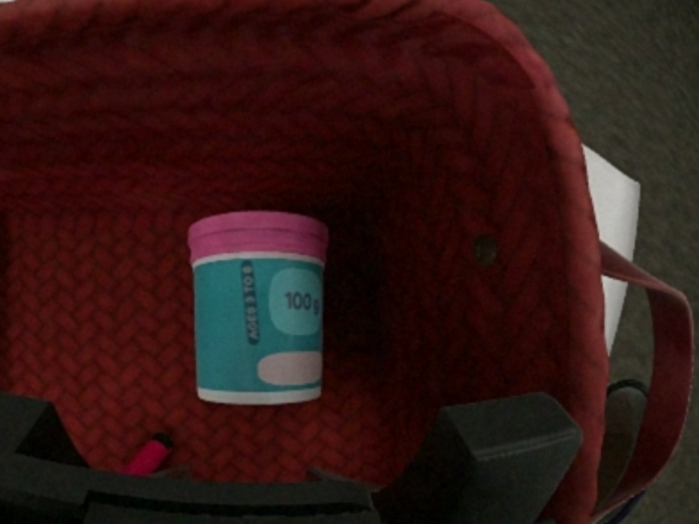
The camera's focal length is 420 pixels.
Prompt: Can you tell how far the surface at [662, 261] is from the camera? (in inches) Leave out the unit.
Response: 51.3

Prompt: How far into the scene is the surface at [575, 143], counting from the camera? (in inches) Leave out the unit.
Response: 4.2

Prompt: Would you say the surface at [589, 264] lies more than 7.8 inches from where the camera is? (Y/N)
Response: N

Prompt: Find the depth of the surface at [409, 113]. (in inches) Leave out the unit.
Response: 6.1

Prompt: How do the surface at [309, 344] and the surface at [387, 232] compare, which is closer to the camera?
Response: surface at [309, 344]

